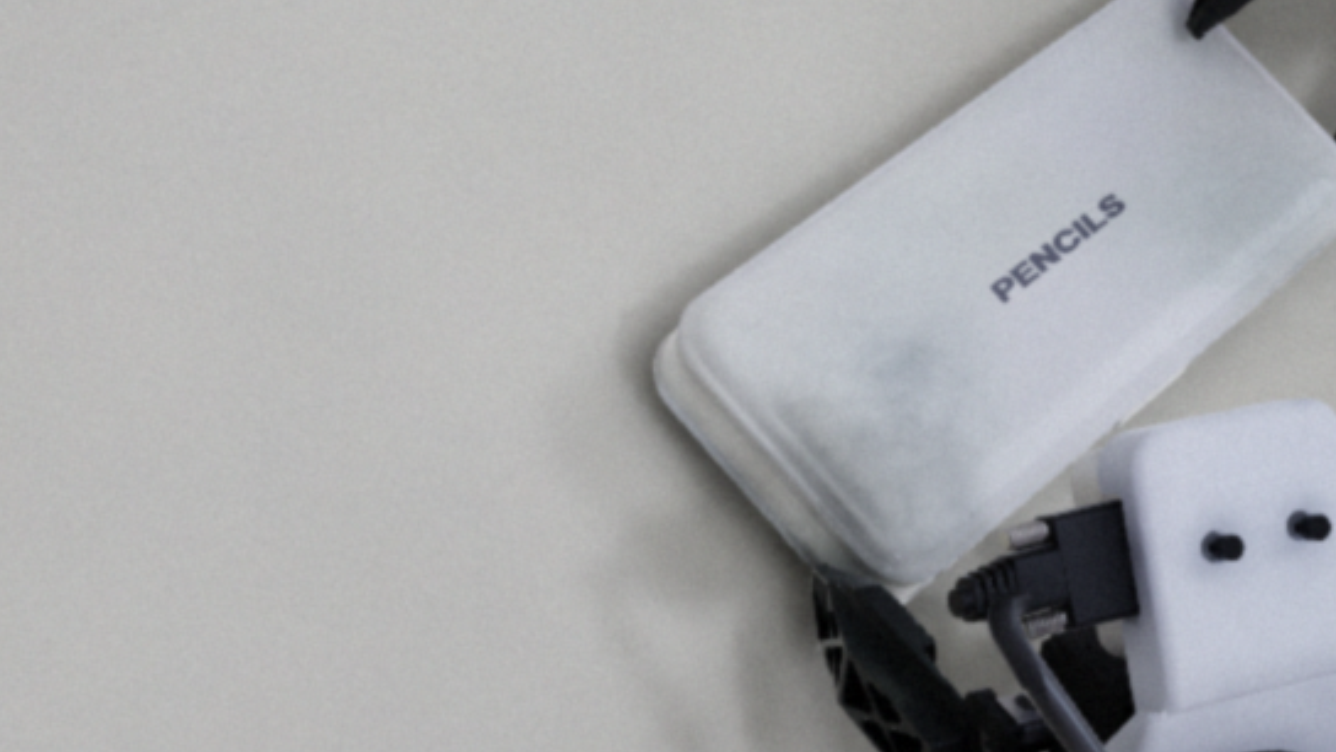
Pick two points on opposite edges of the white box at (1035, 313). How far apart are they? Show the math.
Actual size ~ 8.9 cm
Opposite edges: (901, 151), (1124, 421)
Apparent size = sqrt((1124 - 901)**2 + (421 - 151)**2) = 350 px
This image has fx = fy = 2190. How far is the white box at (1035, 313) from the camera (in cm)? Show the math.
Depth = focal length * actual size / apparent size = 2190 * 8.9 / 350 = 55.7 cm
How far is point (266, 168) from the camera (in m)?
0.549
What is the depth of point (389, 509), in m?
0.521
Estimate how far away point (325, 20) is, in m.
0.569
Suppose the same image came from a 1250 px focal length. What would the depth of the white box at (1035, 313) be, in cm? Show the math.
Depth = focal length * actual size / apparent size = 1250 * 8.9 / 350 = 31.8 cm
